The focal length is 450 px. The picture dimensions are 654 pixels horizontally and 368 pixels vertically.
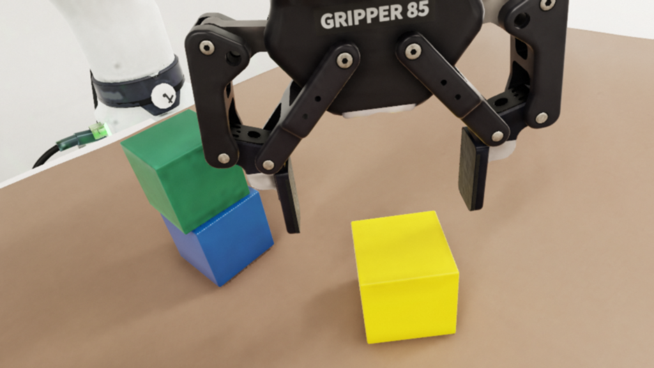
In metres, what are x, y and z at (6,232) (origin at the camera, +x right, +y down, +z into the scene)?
(-0.272, 0.041, 0.379)

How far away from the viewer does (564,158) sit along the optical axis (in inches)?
14.17

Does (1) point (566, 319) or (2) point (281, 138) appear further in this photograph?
(1) point (566, 319)

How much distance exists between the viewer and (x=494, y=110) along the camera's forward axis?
0.195m

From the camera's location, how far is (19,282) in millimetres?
326

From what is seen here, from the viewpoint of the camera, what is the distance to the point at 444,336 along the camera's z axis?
9.58 inches

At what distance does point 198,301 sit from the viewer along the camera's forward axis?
0.286 m

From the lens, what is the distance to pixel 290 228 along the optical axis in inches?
8.58

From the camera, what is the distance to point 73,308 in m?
0.298

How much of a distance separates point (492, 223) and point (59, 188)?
0.387 m

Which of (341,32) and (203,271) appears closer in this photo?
(341,32)

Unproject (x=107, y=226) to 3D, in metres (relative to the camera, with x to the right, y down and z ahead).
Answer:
(-0.179, 0.035, 0.365)

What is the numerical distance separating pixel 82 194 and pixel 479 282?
350 millimetres

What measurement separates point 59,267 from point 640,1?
81.7 centimetres

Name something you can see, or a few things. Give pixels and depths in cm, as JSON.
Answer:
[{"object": "yellow block", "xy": [421, 285], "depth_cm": 21.9}, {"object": "green block", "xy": [175, 172], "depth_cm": 24.2}, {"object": "blue block", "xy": [216, 241], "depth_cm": 27.5}]

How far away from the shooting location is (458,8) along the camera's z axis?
163mm

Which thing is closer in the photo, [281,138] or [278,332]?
[281,138]
